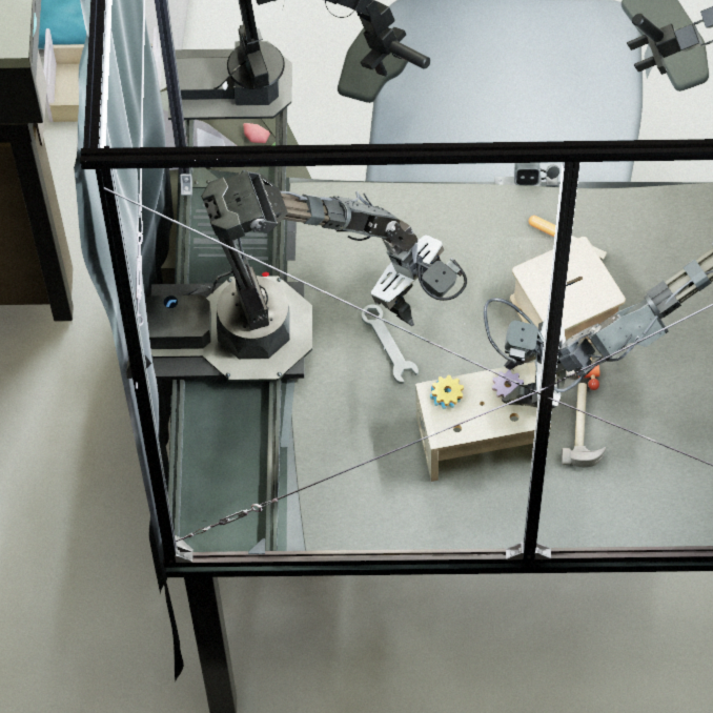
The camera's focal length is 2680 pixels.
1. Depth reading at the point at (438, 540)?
Around 4.53 meters.
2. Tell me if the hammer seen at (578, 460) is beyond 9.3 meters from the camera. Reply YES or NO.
NO.
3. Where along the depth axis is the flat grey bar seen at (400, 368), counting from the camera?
Around 4.67 meters.
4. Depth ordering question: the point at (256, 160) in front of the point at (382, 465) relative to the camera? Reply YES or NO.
YES.
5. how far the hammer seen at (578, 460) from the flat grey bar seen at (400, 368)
Around 0.36 meters.
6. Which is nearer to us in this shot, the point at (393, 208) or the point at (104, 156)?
The point at (104, 156).
